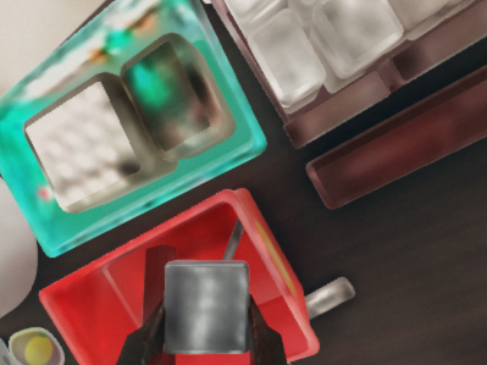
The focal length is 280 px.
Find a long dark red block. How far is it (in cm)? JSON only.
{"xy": [347, 167], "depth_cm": 14.8}
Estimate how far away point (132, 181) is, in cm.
15.7
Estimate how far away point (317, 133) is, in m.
0.13
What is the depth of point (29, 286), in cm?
23.9
